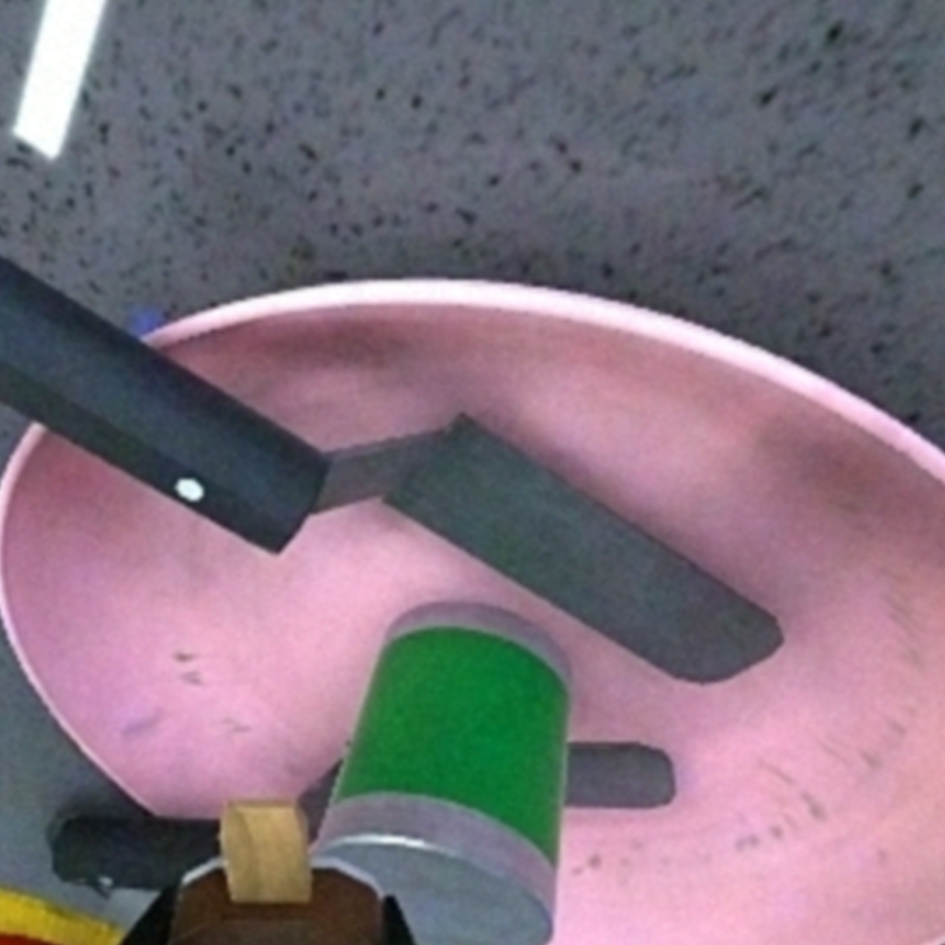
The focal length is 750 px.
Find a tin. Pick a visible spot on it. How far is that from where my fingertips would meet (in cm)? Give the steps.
Where the fingertips would meet: at (284, 926), depth ≈ 9.6 cm
Tin: at (442, 831), depth ≈ 13.2 cm
Ahead = object depth - fingertip depth = 13.2 - 9.6 = 3.6 cm
Right of the fingertips ≈ 2.3 cm
Down from the fingertips ≈ 0.5 cm
Straight-line distance = √(ahead² + right² + down²) = √(3.6² + 2.3² + 0.5²) = 4.3 cm
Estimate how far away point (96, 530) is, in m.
0.183
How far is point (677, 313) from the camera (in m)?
0.130
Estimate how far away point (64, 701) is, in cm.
20.5
